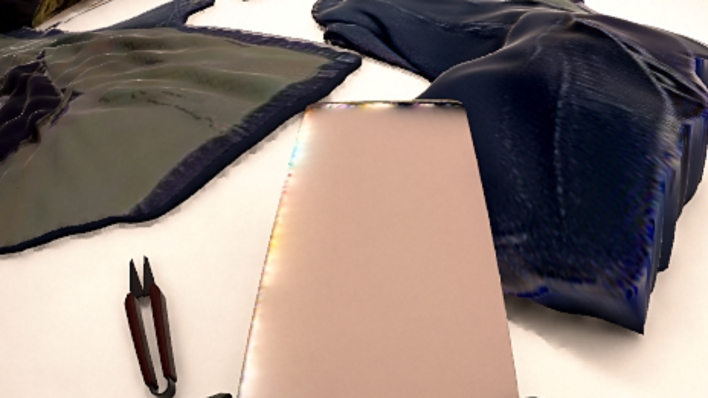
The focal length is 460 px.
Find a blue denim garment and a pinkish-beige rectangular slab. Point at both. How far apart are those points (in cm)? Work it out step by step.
Blue denim garment: pixel (576, 174), depth ≈ 18.6 cm
Pinkish-beige rectangular slab: pixel (344, 343), depth ≈ 11.3 cm
Offset in the image plane ≈ 10.4 cm
Depth offset = 18.6 - 11.3 = 7.3 cm
Straight-line distance = sqrt(offset in the image plane^2 + depth offset^2) = sqrt(10.4^2 + 7.3^2) = 12.7 cm
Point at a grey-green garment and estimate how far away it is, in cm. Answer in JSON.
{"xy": [139, 116], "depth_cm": 30.5}
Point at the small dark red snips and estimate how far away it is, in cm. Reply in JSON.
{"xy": [139, 343], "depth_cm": 18.8}
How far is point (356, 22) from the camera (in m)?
0.407
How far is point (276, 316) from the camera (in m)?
0.119
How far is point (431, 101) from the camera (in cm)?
19.1
